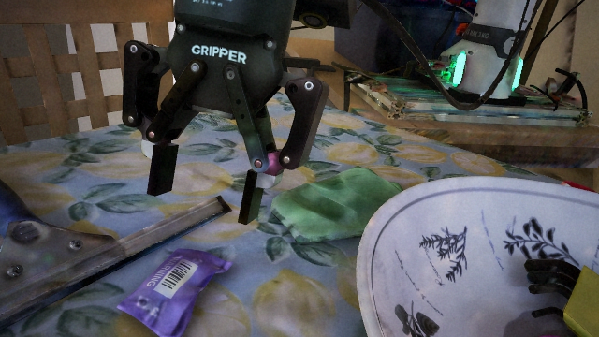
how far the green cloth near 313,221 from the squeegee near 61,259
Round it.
Approx. 20 centimetres
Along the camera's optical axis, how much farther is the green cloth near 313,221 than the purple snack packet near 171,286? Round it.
Approx. 10 centimetres
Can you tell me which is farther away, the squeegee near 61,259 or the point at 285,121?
The point at 285,121
